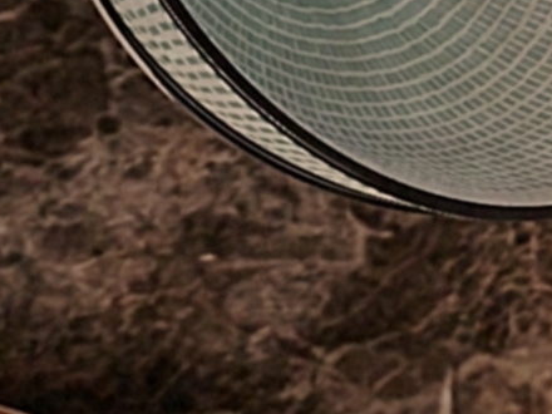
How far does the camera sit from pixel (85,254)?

Roughly 26.1 cm.

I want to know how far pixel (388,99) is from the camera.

Roughly 21.5 cm.

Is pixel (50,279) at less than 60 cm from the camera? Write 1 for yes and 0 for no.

1

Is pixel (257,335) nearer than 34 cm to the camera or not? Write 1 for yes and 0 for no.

1

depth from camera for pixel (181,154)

Roughly 26.2 cm.

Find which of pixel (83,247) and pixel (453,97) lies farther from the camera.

Pixel (83,247).

